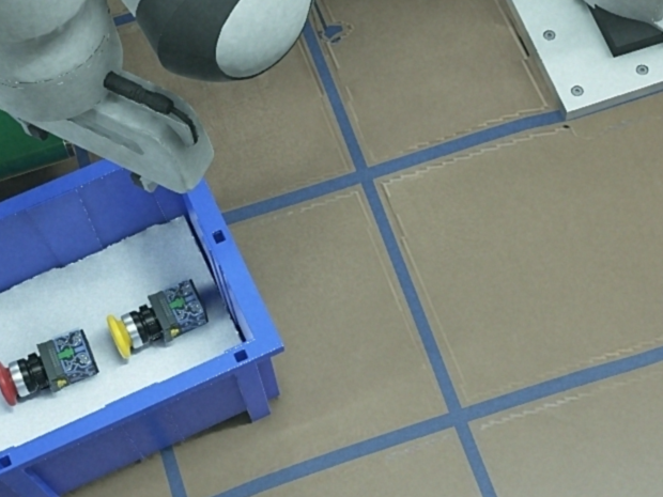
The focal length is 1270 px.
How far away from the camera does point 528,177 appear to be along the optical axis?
1151 mm

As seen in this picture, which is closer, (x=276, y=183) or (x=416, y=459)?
(x=416, y=459)

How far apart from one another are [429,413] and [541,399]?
0.095 metres

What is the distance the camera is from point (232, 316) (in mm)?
1099

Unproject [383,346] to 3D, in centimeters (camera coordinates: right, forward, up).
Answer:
(4.4, 109.1, -8.4)

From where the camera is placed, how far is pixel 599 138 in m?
1.164

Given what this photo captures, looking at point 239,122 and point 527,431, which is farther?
point 239,122

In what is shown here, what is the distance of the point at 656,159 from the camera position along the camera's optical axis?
1.153 meters

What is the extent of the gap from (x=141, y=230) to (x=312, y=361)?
0.623ft

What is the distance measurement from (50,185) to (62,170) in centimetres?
17.0

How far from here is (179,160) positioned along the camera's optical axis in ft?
2.660

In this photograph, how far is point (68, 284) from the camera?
110.1 cm

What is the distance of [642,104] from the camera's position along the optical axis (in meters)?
1.177

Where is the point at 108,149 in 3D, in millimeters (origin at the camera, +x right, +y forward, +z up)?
(-148, 844, 66)

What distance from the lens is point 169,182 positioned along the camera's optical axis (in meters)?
0.841

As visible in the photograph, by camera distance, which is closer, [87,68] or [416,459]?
[87,68]

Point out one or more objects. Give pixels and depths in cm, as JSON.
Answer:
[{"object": "red-capped button", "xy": [62, 371], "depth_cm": 103.6}, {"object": "yellow-capped button", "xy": [174, 314], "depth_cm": 105.1}]

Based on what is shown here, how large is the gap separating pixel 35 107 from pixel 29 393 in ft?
1.132
